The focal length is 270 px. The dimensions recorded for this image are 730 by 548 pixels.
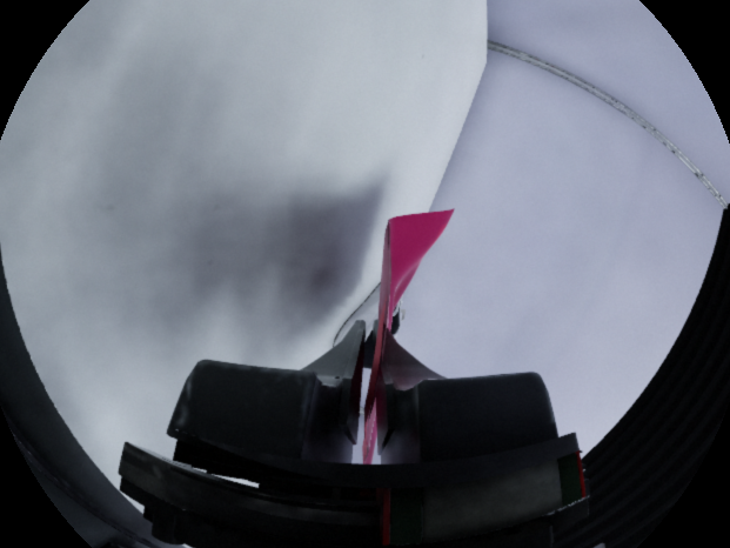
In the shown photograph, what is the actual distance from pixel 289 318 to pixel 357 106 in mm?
187

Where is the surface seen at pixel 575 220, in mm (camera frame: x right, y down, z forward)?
(520, -131, 507)

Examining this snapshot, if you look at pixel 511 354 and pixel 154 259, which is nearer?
pixel 154 259

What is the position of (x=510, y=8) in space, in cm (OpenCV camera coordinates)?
(31.2, -56.4, 30.2)

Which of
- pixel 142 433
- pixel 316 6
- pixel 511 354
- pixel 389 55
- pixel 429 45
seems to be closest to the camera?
pixel 316 6

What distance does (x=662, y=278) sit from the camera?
410 millimetres

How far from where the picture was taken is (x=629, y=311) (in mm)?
472

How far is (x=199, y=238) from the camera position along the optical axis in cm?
10.8

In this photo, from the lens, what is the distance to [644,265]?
0.435 metres

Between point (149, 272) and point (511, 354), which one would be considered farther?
point (511, 354)

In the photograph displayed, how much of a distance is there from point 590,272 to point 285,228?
0.717 m

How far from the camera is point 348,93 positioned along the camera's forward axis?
151mm

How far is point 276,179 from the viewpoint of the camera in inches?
5.46

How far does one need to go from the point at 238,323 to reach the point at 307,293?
0.287ft

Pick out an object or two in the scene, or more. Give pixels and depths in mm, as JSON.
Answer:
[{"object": "pinkish-red rectangular sheet", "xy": [402, 241], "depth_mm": 227}]

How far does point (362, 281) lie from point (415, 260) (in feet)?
0.499

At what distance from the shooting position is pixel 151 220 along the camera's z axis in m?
0.080

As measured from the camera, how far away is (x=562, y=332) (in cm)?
56.5
